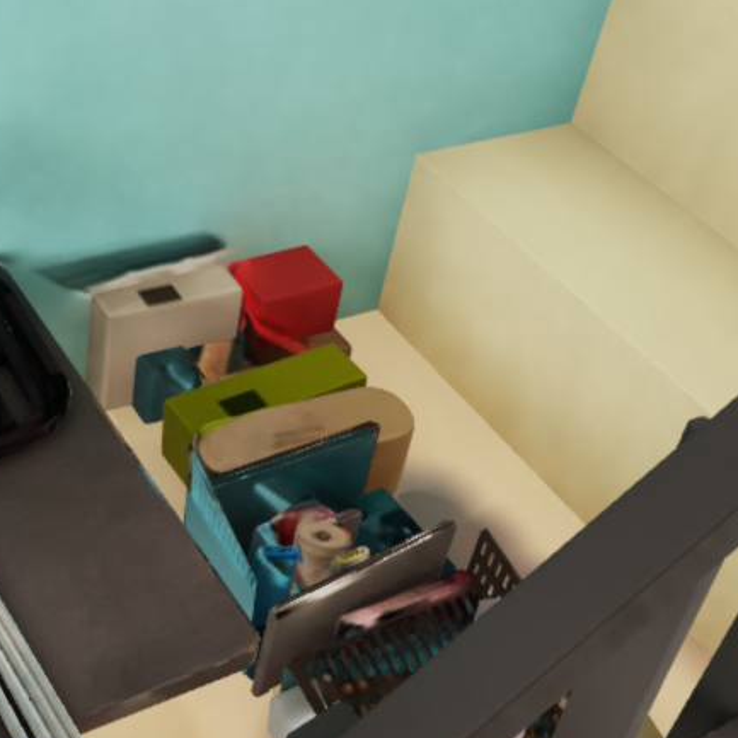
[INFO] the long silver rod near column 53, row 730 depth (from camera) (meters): 1.04
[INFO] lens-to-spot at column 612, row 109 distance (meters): 1.91
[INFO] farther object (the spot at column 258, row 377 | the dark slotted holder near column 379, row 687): spot at column 258, row 377
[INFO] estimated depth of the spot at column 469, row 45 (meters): 1.76
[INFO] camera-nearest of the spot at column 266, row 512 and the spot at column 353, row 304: spot at column 266, row 512
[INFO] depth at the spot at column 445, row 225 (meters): 1.81
